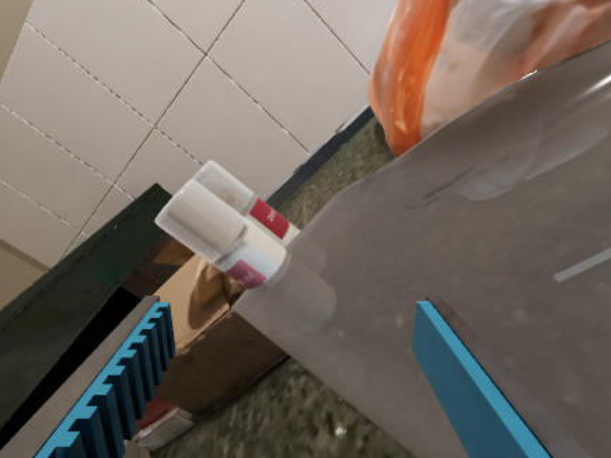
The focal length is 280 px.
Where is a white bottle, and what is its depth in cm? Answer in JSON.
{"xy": [265, 254], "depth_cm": 25.4}
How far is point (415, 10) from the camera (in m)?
0.287
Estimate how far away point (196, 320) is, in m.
0.281
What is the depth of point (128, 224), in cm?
55.7
